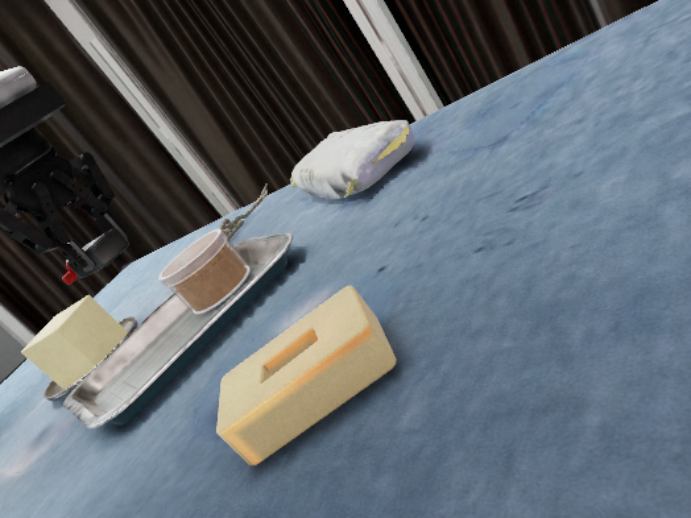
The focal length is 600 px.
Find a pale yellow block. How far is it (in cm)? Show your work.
Pixel: (336, 363)
Endpoints: (219, 434), (378, 321)
Apparent size = sqrt((378 - 219)^2 + (434 - 321)^2) = 195 px
Actual size: about 10.7 cm
Depth = focal length * actual size / apparent size = 600 * 10.7 / 195 = 32.9 cm
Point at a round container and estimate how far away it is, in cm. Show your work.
Pixel: (215, 262)
Endpoints: (178, 296), (235, 249)
Apparent size = sqrt((235 - 178)^2 + (296 - 249)^2) = 74 px
Actual size: about 7.6 cm
Depth = focal length * actual size / apparent size = 600 * 7.6 / 74 = 61.6 cm
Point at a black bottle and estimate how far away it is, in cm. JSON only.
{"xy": [103, 249], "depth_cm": 69.3}
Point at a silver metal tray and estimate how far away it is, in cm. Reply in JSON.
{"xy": [136, 374], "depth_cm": 60.1}
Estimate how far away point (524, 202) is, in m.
0.394
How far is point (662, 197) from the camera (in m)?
0.307
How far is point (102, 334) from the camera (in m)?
0.710
